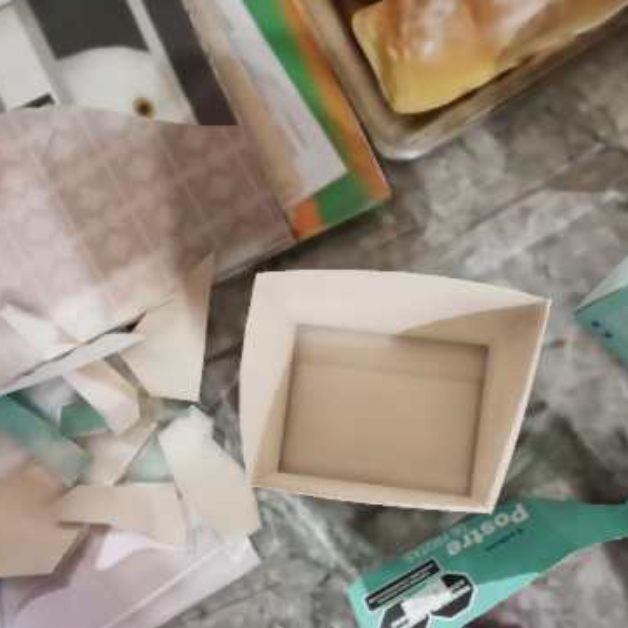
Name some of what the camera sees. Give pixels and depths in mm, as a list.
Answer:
- open cardboard box (456,404): 354 mm
- glazed bread roll (463,0): 332 mm

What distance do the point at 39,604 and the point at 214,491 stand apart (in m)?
0.115

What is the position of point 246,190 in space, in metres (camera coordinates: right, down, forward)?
(-0.035, -0.062, 0.364)

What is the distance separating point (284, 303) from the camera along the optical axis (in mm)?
311

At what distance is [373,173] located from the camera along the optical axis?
36.6cm

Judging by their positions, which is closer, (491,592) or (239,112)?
(491,592)

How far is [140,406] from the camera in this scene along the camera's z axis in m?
0.365

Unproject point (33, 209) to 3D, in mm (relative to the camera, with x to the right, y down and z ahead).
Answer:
(-145, -52, 371)

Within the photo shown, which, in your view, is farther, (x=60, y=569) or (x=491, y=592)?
(x=60, y=569)

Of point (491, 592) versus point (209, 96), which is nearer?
point (491, 592)

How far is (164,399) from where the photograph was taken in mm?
367

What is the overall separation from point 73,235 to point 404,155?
0.176 m

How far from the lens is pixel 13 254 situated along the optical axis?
1.207 feet

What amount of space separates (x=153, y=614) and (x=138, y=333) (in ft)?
0.491

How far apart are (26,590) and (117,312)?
0.520 feet

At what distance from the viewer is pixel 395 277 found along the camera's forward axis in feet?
0.824

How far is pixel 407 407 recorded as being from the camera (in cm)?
35.6

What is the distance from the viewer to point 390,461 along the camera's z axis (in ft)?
1.156
